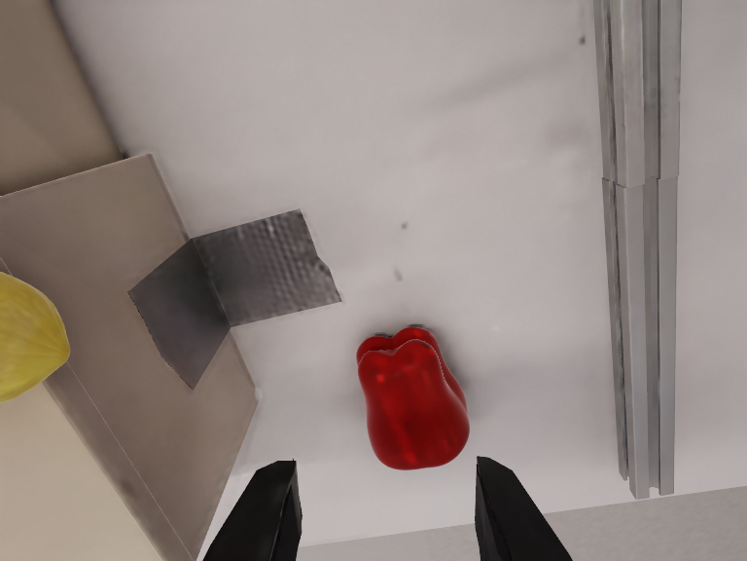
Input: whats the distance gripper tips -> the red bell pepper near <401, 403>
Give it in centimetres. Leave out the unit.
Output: 6.7
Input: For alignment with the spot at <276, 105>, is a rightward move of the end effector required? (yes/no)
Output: no
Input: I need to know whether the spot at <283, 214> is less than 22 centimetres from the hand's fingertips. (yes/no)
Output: yes
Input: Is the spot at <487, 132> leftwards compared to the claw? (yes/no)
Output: no
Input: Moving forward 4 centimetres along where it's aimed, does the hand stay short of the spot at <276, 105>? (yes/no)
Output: yes
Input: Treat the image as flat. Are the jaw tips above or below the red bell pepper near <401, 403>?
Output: below
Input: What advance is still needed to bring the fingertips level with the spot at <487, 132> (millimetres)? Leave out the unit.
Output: 94
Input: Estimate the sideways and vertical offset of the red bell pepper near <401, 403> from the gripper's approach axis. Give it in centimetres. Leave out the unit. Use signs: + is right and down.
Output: [0.9, 1.5]
